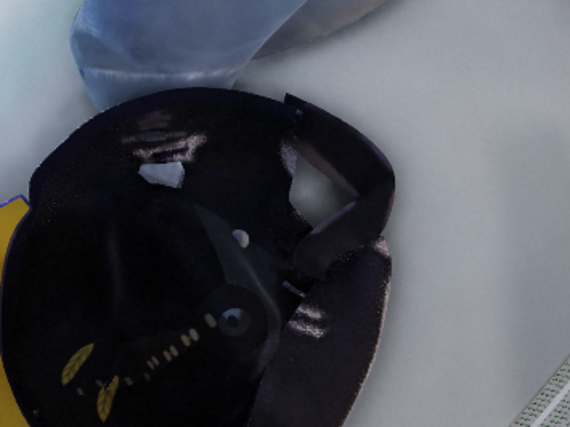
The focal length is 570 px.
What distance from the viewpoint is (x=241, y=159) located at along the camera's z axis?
292 mm

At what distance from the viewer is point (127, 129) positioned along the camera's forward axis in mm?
270

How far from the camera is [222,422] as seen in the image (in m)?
0.24

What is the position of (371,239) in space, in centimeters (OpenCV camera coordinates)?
(4.0, 1.3, 26.5)

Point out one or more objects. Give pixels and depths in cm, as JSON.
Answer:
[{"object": "black cap", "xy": [212, 347], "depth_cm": 22.8}]

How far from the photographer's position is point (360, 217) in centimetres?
26.8

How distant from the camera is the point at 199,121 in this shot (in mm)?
281

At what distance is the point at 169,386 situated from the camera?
24.7 cm

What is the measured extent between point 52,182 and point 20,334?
0.08 metres

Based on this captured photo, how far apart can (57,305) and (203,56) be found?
5.70 inches

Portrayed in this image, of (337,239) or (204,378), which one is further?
(337,239)

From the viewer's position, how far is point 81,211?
277 millimetres

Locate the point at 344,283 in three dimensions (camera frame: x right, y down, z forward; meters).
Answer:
(0.027, 0.032, 0.258)

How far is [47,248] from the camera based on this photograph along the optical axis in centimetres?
27.4

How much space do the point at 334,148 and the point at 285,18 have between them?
0.07m

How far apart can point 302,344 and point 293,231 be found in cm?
5.6
